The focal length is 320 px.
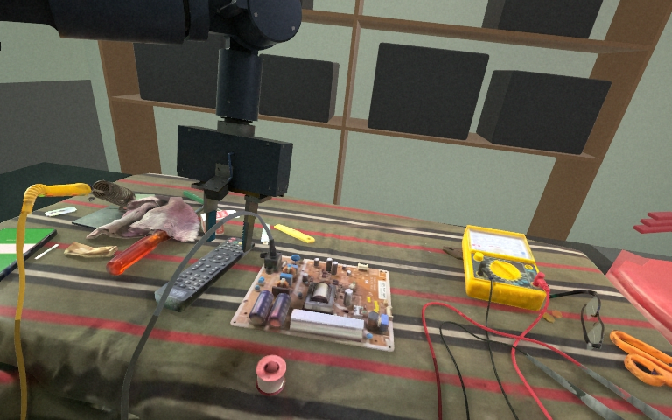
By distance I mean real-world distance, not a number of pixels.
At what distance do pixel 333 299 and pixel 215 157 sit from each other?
25.6 centimetres

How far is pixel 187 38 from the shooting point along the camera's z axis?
35.5 cm

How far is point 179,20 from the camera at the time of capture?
1.057ft

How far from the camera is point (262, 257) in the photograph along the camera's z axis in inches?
19.78

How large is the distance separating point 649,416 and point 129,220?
73.1cm

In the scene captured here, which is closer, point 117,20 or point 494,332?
point 117,20

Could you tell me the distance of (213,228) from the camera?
381 mm

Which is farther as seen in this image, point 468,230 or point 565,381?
point 468,230

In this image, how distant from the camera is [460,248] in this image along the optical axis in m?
0.593

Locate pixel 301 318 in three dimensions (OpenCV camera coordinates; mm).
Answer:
(-40, 126, 373)

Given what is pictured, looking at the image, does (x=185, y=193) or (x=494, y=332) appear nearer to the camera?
(x=494, y=332)

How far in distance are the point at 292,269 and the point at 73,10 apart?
1.182 ft

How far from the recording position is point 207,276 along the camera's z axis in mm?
436

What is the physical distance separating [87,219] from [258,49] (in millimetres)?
434

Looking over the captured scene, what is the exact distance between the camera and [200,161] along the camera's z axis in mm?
457

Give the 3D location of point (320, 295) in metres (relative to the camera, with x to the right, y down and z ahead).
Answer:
(-0.020, 0.110, 0.413)

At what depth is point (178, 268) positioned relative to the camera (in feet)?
1.140
